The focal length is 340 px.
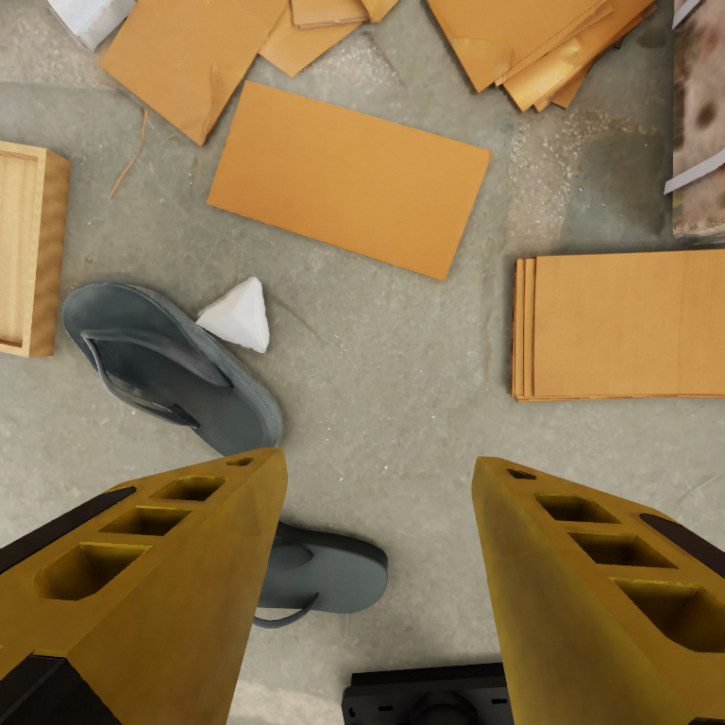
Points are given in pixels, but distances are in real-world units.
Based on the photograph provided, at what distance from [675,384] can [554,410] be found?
94mm

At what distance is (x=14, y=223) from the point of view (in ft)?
1.126

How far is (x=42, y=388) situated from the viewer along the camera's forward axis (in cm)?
36.6

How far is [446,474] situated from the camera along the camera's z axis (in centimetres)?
33.6

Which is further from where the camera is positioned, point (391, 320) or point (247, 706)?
point (247, 706)

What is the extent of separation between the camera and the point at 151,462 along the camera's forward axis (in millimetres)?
363

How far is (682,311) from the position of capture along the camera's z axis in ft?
0.933

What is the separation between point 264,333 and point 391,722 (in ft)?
1.332

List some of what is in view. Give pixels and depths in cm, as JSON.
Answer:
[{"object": "wooden tray", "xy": [34, 341], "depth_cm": 33.9}, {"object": "brown sheet", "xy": [412, 227], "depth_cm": 31.4}, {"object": "grey flip flop", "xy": [135, 325], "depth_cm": 32.2}, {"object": "white foam chunk", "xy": [245, 310], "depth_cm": 30.4}]

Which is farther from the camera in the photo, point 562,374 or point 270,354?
point 270,354

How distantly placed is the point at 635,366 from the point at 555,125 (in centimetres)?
22.4

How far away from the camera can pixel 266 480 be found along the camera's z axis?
0.272 feet

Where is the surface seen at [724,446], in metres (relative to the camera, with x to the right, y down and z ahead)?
(0.334, 0.077, 0.311)

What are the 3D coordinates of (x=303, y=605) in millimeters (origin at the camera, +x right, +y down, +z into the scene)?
(-58, 241, 334)

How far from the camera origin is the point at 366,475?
344 mm

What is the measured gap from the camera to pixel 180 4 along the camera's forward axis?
1.029 feet

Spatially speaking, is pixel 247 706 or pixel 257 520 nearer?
pixel 257 520

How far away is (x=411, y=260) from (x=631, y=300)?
7.47 inches
